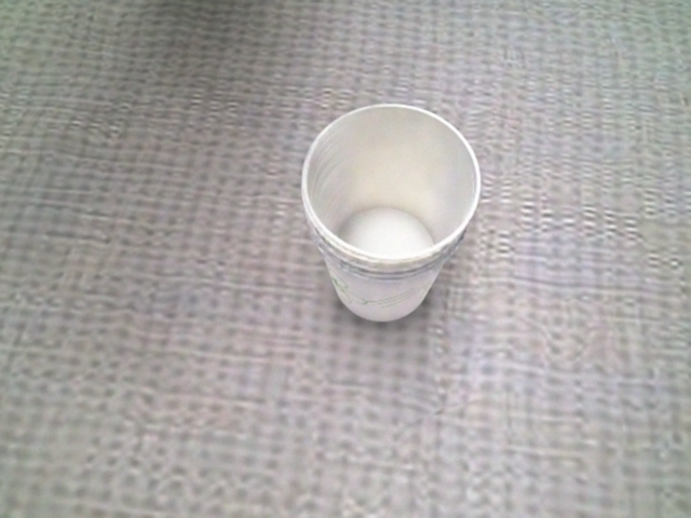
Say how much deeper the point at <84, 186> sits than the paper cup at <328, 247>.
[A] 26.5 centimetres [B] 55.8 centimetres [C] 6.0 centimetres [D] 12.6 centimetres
D
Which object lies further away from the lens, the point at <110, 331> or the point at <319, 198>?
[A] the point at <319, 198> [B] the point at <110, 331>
B
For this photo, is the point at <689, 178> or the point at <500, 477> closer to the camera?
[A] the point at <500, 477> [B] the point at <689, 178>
A
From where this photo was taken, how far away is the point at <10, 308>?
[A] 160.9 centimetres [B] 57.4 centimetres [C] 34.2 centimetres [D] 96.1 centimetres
C
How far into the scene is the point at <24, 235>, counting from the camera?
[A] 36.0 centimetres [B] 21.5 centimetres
A
